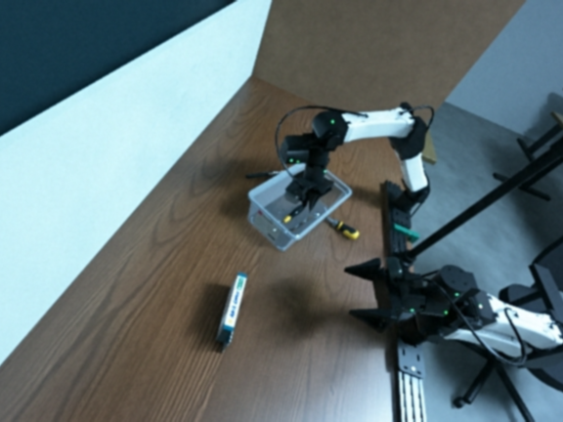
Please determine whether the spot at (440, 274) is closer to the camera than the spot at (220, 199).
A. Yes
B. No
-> A.
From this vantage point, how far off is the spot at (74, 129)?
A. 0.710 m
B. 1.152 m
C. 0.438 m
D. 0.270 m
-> C.
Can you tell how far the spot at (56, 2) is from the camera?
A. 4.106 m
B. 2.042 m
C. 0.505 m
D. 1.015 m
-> C.
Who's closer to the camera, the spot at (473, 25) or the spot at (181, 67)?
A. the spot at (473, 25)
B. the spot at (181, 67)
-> B.
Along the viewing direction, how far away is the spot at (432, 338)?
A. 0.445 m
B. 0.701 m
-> B.
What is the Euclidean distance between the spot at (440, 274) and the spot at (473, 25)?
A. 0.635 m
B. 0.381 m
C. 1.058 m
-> C.
